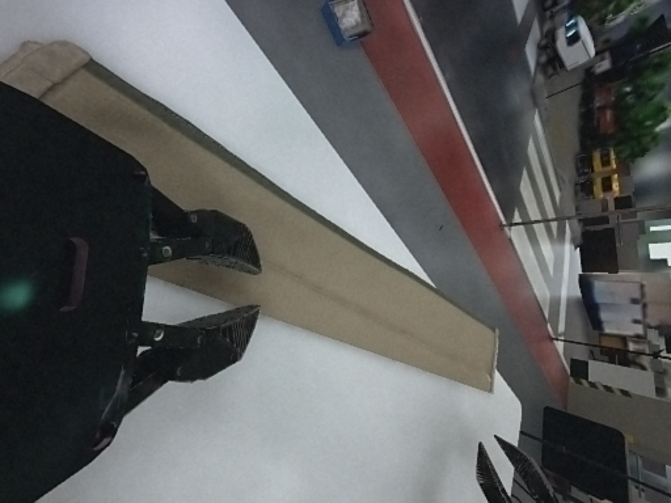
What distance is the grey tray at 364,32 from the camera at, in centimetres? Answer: 141.3 centimetres
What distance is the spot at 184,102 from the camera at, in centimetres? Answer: 19.5 centimetres
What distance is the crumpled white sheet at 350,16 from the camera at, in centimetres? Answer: 135.6 centimetres
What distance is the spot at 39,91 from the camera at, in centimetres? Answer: 14.5 centimetres
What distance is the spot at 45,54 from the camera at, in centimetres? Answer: 14.7 centimetres
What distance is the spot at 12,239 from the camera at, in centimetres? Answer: 4.5 centimetres
